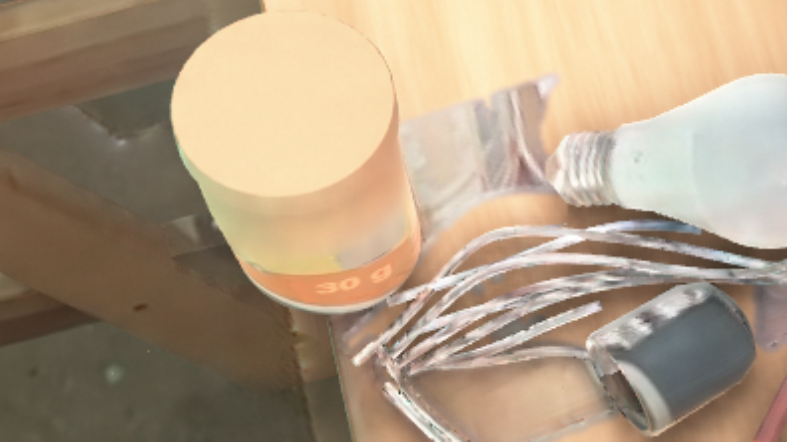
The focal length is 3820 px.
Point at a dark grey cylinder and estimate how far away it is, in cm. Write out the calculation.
Position in the image: (696, 329)
Endpoints: (645, 304), (707, 403)
Size in pixels = √((707 - 645)² + (403 - 304)²) = 117 px
Physical size ≈ 3.8 cm
Depth = focal length × physical size / size in pixels = 3820 × 3.8 / 117 = 124.1 cm
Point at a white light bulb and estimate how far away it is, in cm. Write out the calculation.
Position in the image: (728, 140)
Endpoints: (683, 103), (727, 238)
Size in pixels = √((727 - 683)² + (238 - 103)²) = 142 px
Physical size ≈ 4.8 cm
Depth = focal length × physical size / size in pixels = 3820 × 4.8 / 142 = 129.1 cm
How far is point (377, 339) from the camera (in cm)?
129.6
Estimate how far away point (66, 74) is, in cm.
185.3
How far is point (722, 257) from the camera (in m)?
1.30
